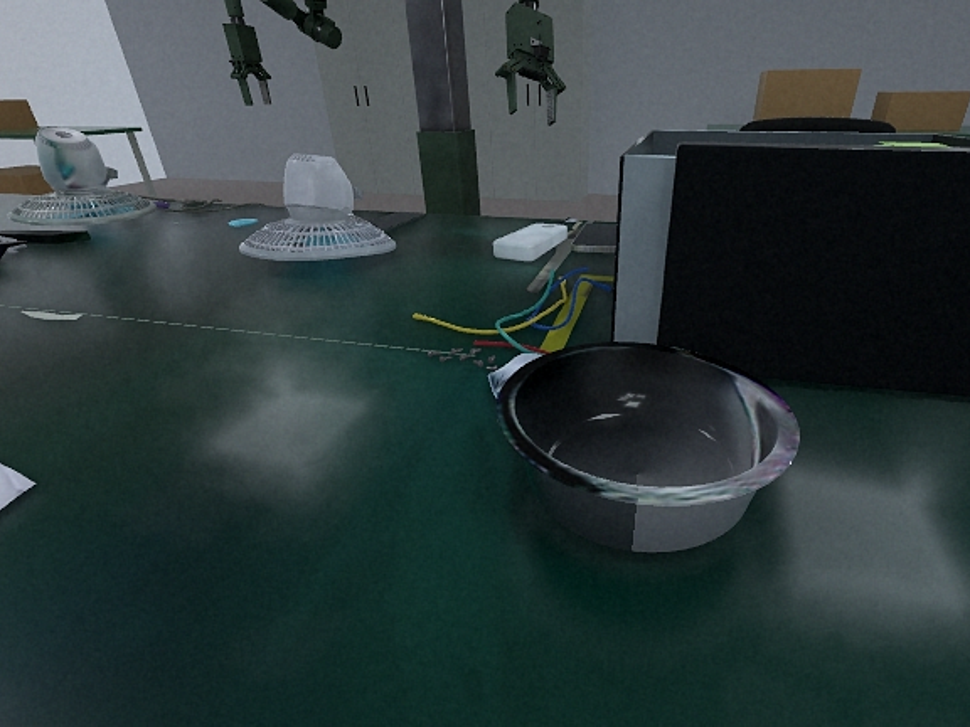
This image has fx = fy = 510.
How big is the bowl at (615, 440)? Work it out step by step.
Real span ~ 15.6 cm
Edge pixels: (512, 446), (798, 446)
Apparent span = 798 - 512 = 286 px
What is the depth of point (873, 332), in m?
0.41
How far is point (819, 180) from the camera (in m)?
0.37
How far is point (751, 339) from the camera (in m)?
0.43
